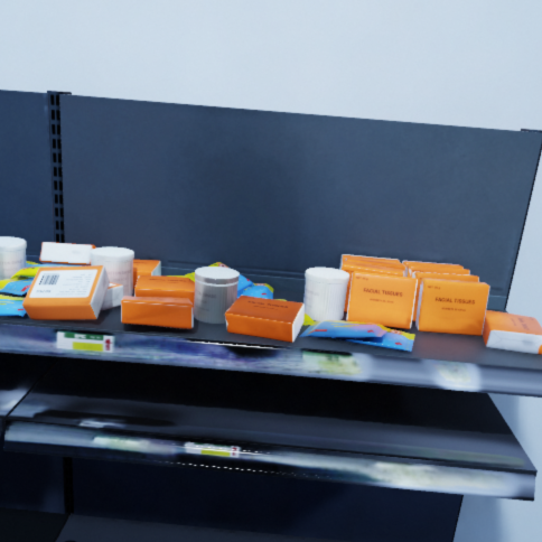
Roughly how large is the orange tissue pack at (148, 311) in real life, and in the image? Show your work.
Actual span ≈ 11.0 cm
Opposite edges: (121, 311), (193, 313)
Apparent span = √((193 - 121)² + (313 - 311)²) = 72 px
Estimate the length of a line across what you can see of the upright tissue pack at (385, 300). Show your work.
Actual span ≈ 11.0 cm
Opposite edges: (349, 296), (414, 304)
Apparent span = √((414 - 349)² + (304 - 296)²) = 65 px
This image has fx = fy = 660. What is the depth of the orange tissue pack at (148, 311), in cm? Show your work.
Depth = focal length × actual span / apparent span = 660 × 11.0 / 72 = 100.8 cm
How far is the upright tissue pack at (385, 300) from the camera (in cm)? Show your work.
Depth = focal length × actual span / apparent span = 660 × 11.0 / 65 = 111.7 cm
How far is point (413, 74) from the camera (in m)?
1.199
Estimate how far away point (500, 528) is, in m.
1.545
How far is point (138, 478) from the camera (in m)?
1.485
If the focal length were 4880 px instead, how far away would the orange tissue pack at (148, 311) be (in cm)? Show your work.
Depth = focal length × actual span / apparent span = 4880 × 11.0 / 72 = 745.6 cm
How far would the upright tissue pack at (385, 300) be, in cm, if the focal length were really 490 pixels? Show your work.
Depth = focal length × actual span / apparent span = 490 × 11.0 / 65 = 82.9 cm
